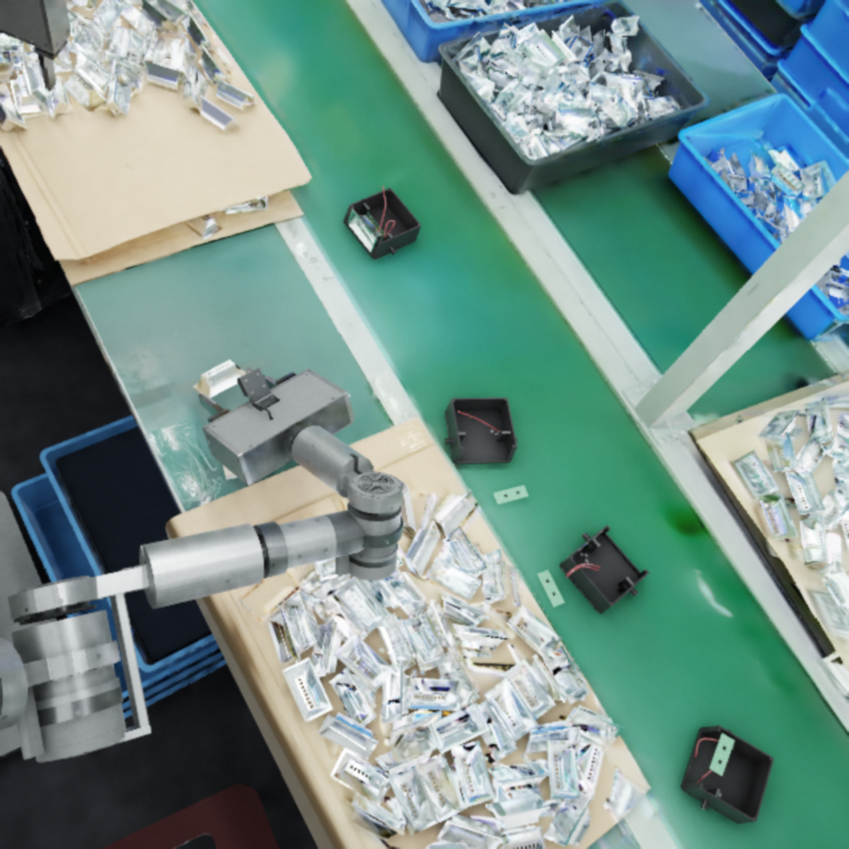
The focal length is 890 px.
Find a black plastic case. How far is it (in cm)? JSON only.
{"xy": [594, 569], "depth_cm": 114.6}
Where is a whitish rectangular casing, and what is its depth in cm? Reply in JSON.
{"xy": [414, 604], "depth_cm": 108.7}
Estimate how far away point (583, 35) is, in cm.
159.4
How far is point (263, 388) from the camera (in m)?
1.044
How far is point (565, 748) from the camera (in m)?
1.039
